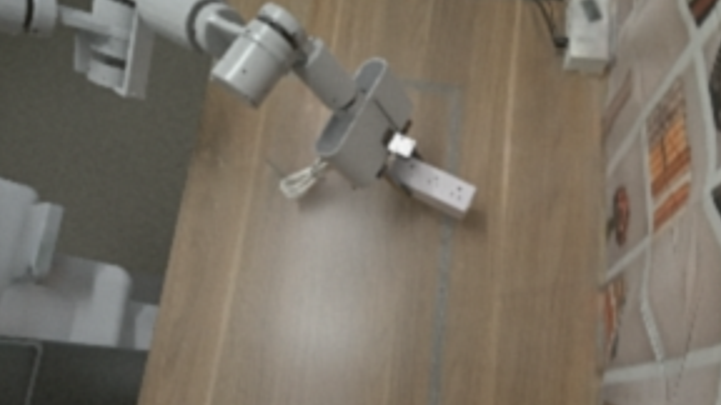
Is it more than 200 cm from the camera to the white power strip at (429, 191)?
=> nope
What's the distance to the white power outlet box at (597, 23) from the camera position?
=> approximately 92.4 cm
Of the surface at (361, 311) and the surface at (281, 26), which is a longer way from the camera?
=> the surface at (361, 311)
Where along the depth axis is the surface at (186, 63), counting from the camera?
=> approximately 212.5 cm
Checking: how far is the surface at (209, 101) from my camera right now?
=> approximately 102.3 cm
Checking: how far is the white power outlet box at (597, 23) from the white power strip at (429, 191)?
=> approximately 46.5 cm
